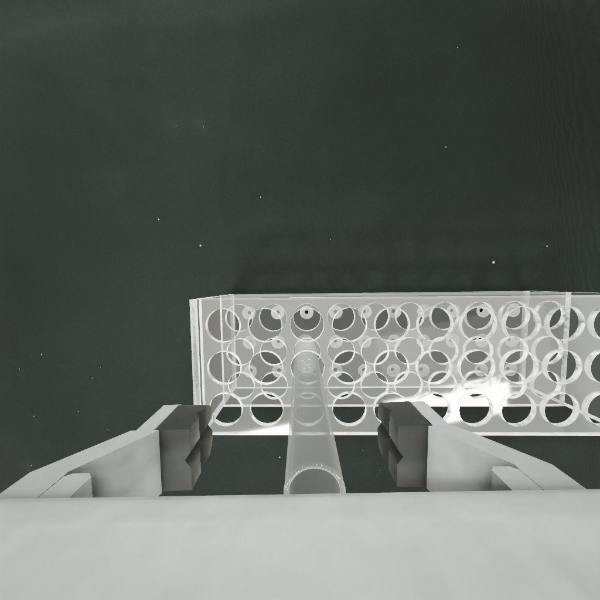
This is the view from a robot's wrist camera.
Input: The spot at (x=280, y=109) right of the gripper?
Output: no
Input: What is the depth value of the spot at (x=592, y=122)?
Output: 201 millimeters
Input: Must the jaws be moved left so they line up with the spot at (x=565, y=93)?
Output: no
